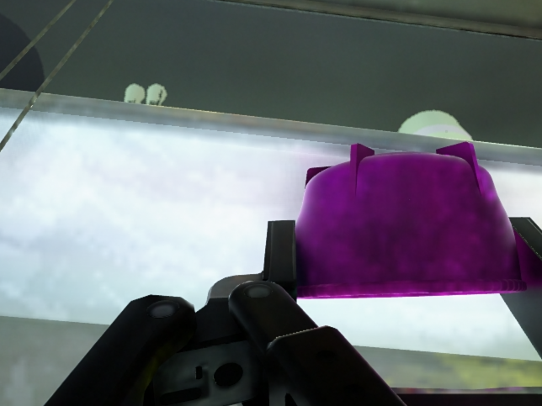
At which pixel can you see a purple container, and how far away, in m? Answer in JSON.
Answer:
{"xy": [451, 256], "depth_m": 0.131}

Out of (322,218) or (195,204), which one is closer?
(322,218)

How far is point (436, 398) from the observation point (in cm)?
9.7

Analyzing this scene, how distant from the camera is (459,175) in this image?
0.458 feet

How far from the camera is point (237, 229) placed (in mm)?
203

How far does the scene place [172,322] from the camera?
0.11 metres

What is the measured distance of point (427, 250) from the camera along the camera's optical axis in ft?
0.43

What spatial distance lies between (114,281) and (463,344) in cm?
13.1

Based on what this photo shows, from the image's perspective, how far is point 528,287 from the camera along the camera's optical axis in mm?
145

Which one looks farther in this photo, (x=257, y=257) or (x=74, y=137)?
(x=257, y=257)

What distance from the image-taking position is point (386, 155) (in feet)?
0.47

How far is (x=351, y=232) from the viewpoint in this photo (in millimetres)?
136

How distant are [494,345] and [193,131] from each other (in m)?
0.14

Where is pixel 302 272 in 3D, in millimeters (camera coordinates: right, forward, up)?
(7, 146, -16)

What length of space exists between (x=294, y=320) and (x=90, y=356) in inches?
1.39

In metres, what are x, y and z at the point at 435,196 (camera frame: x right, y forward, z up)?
(0.036, 0.135, 0.001)

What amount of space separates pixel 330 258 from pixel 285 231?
21 mm

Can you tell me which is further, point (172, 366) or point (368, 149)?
point (368, 149)
